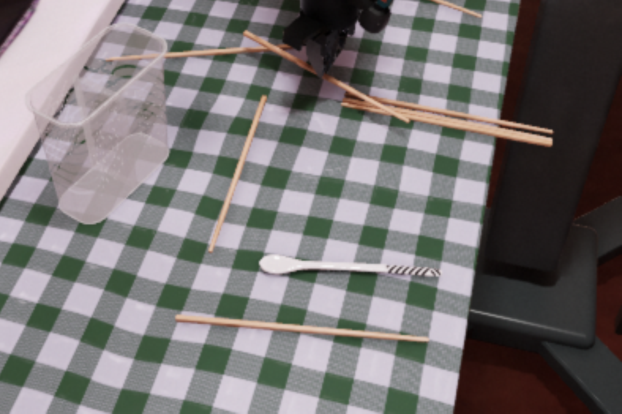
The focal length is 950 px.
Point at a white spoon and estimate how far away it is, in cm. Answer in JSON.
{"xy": [275, 264], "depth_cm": 96.9}
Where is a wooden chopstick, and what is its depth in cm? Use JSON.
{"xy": [243, 323], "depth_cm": 91.8}
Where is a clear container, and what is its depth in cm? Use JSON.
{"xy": [114, 127], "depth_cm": 99.8}
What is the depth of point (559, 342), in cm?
158.5
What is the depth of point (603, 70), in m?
1.292
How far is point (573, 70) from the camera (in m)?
1.307
